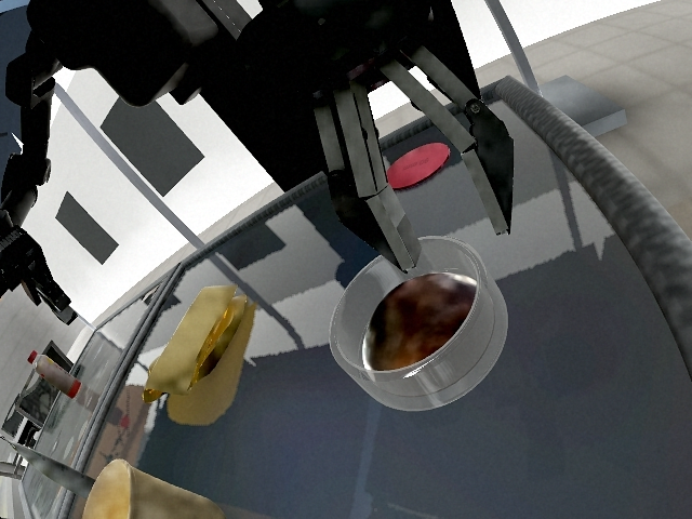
How much distance separates the camera from the spot at pixel (x=641, y=135)? Use meters. Format: JSON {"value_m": 0.994}
Give the depth of the plastic drink bottle located at (x=50, y=372) relative to the camera. Use meters. Format: JSON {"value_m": 0.633}
Give an estimate of the distance between the crinkled gold sheet located at (x=191, y=346) and the plastic drink bottle located at (x=50, y=372). Use meters. Format: JSON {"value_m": 0.757}
Compared with the crinkled gold sheet located at (x=191, y=346), is the small round dish located at (x=433, y=342) farther from the camera? Format: JSON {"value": false}
